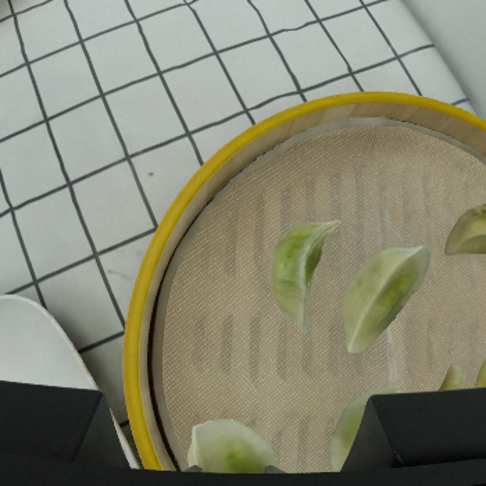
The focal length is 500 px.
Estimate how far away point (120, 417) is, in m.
0.259
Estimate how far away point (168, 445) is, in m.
0.234
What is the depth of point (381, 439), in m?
0.045
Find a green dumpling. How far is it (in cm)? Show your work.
Position in the image: (389, 288)
Opposite edges: (345, 334), (413, 247)
Size in the image = √((413 − 345)² + (334 − 247)²) = 110 px
Real size ≈ 5.4 cm
Distance = focal length × real size / size in the image = 500 × 5.4 / 110 = 24.5 cm
